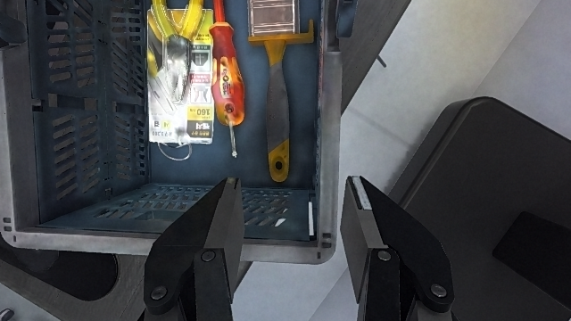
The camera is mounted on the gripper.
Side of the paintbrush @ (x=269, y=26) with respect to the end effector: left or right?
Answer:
Left
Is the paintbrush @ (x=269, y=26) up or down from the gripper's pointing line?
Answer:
Up
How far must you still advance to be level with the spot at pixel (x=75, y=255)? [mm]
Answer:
About 139 mm
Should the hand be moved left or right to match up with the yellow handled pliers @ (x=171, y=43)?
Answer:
Left
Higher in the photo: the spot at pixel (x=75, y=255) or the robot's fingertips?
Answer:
The robot's fingertips
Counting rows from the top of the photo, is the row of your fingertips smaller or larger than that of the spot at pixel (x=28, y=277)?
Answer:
Smaller
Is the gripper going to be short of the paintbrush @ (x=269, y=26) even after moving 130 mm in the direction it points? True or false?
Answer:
True
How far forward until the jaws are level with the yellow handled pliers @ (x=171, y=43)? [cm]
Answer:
About 21.1 cm
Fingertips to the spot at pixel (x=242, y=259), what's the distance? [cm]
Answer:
About 5.9 cm
